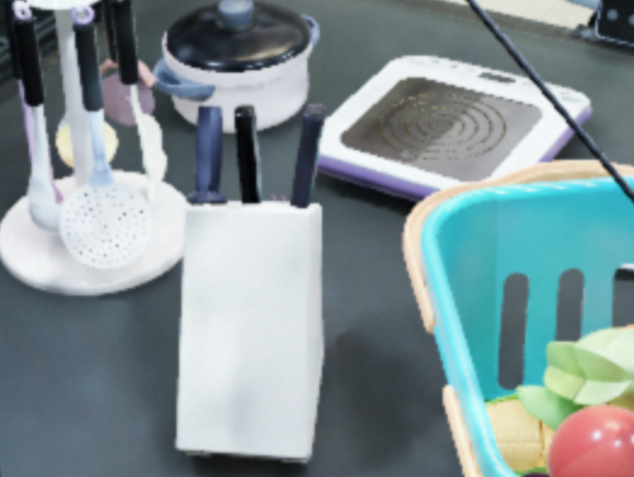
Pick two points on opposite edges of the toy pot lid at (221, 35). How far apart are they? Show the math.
True size ≈ 11.1 cm
Endpoints: (167, 35), (312, 35)
Size in pixels = 312 − 167 = 145 px
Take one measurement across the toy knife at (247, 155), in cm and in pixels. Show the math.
True size ≈ 5.5 cm
Endpoints: (244, 104), (251, 205)
Size in pixels = √((251 − 244)² + (205 − 104)²) = 101 px
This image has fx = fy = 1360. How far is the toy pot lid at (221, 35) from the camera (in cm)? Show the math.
Depth = focal length × true size ÷ size in pixels = 1360 × 11.1 ÷ 145 = 104.1 cm
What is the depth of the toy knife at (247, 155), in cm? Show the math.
Depth = focal length × true size ÷ size in pixels = 1360 × 5.5 ÷ 101 = 74.1 cm
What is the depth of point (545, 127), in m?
0.954
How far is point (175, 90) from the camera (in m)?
1.019
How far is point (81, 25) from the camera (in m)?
0.814
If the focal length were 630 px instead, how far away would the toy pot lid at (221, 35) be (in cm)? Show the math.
Depth = focal length × true size ÷ size in pixels = 630 × 11.1 ÷ 145 = 48.2 cm
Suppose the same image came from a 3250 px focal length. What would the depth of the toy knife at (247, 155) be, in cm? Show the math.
Depth = focal length × true size ÷ size in pixels = 3250 × 5.5 ÷ 101 = 177.0 cm
